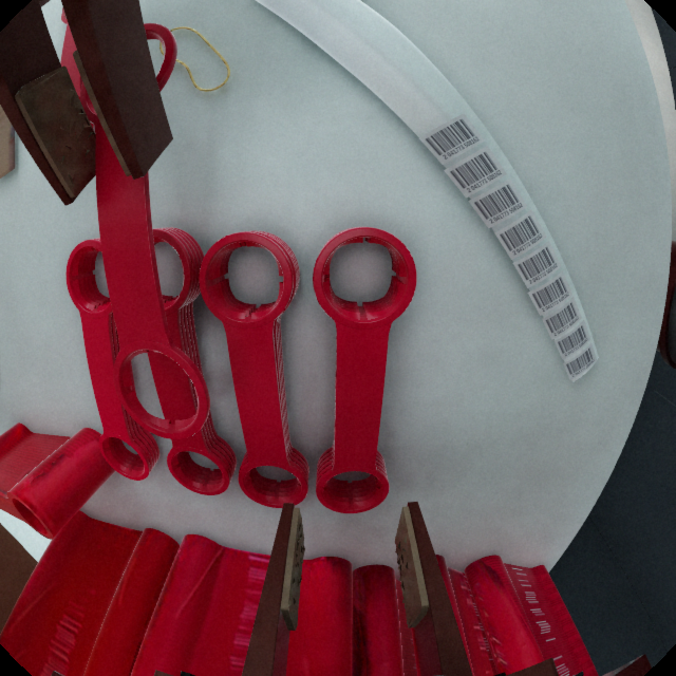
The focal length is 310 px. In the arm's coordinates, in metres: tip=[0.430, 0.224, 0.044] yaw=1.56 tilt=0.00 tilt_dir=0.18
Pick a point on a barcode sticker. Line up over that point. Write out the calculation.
Barcode sticker: pixel (467, 177)
Going straight down, the gripper lands at: (347, 447)
Gap right in the image ≈ 0.052 m
Gap up in the image ≈ 0.123 m
Image right, in the arm's axes = (cos(yaw), sin(yaw)) = (cos(1.56), sin(1.56)) = (0.011, 1.000)
Image up, in the arm's axes = (-sin(yaw), cos(yaw)) = (-1.000, 0.011)
Move = gap right * image right + gap up * image up = 0.052 * (0.011, 1.000) + 0.123 * (-1.000, 0.011) = (-0.122, 0.053) m
Target = tip + move = (0.430, 0.224) + (-0.122, 0.053) = (0.308, 0.277) m
Length of the move = sqrt((-0.122)^2 + 0.053^2) = 0.133 m
Already lined up (within 0.02 m)? 0.133 >= 0.02, so no
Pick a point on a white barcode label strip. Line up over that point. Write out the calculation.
White barcode label strip: pixel (359, 48)
Going straight down, the gripper lands at: (347, 447)
Gap right in the image ≈ 0.005 m
Gap up in the image ≈ 0.183 m
Image right, in the arm's axes = (cos(yaw), sin(yaw)) = (cos(1.56), sin(1.56)) = (0.011, 1.000)
Image up, in the arm's axes = (-sin(yaw), cos(yaw)) = (-1.000, 0.011)
Move = gap right * image right + gap up * image up = 0.005 * (0.011, 1.000) + 0.183 * (-1.000, 0.011) = (-0.183, 0.007) m
Target = tip + move = (0.430, 0.224) + (-0.183, 0.007) = (0.247, 0.231) m
Length of the move = sqrt((-0.183)^2 + 0.007^2) = 0.183 m
Already lined up (within 0.02 m)? 0.183 >= 0.02, so no
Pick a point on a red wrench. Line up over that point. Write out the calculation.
Red wrench: pixel (352, 350)
Going straight down, the gripper lands at: (347, 447)
Gap right in the image ≈ 0.001 m
Gap up in the image ≈ 0.050 m
Image right, in the arm's axes = (cos(yaw), sin(yaw)) = (cos(1.56), sin(1.56)) = (0.011, 1.000)
Image up, in the arm's axes = (-sin(yaw), cos(yaw)) = (-1.000, 0.011)
Move = gap right * image right + gap up * image up = 0.001 * (0.011, 1.000) + 0.050 * (-1.000, 0.011) = (-0.050, 0.002) m
Target = tip + move = (0.430, 0.224) + (-0.050, 0.002) = (0.380, 0.226) m
Length of the move = sqrt((-0.050)^2 + 0.002^2) = 0.050 m
Already lined up (within 0.02 m)? 0.050 >= 0.02, so no
